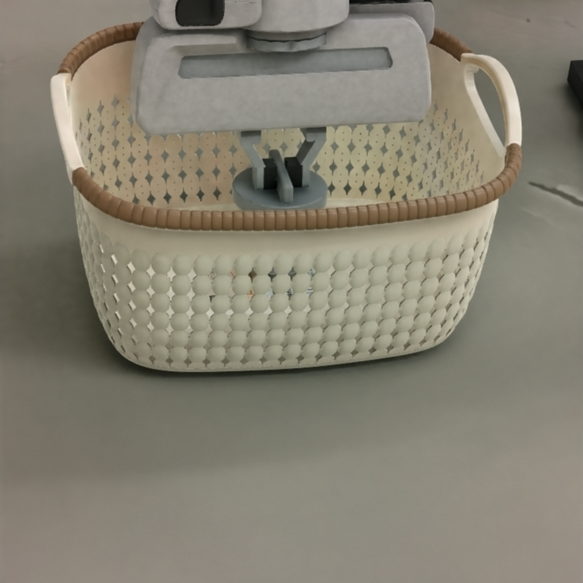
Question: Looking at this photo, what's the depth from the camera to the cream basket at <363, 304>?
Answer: 1.28 m

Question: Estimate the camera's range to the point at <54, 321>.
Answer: 1.25 m

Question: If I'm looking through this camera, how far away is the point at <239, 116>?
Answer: 1.22 m

